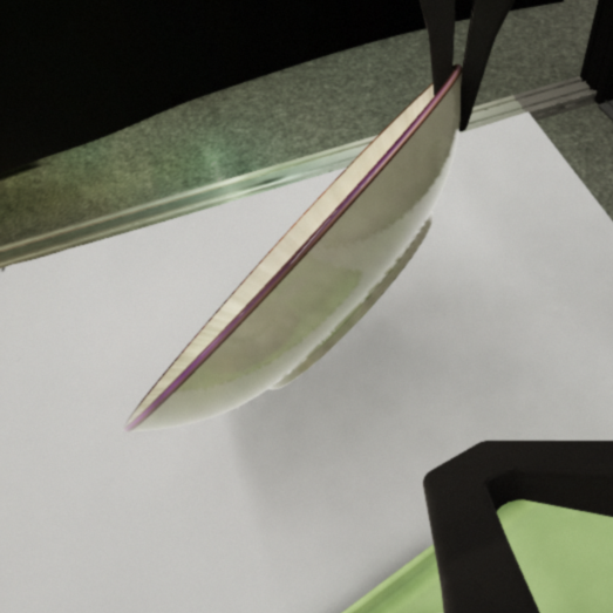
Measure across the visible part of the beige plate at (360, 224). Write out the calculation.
True size ≈ 12.8 cm
Edge pixels: (187, 424), (459, 127)
Apparent size = √((459 − 187)² + (424 − 127)²) = 403 px
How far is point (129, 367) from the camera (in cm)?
38.4
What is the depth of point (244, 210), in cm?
45.0
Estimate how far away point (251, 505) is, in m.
0.33
